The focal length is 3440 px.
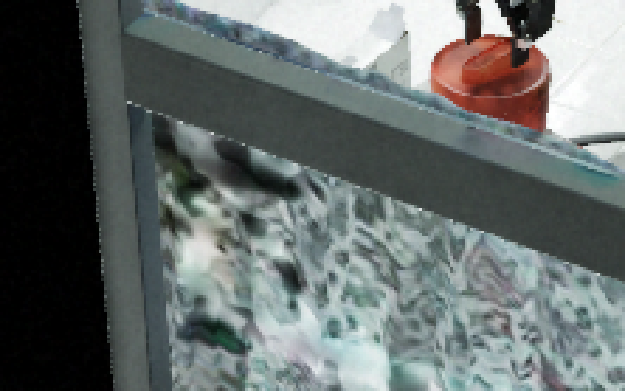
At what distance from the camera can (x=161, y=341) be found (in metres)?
2.698

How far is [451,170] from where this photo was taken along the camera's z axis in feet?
7.828

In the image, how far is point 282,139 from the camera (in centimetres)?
246.5

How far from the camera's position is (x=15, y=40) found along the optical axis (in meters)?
2.572

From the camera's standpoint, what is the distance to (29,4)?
8.336ft

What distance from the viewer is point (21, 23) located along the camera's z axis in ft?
8.393

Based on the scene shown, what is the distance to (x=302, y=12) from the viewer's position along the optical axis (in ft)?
13.027

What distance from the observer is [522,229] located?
237.9 cm
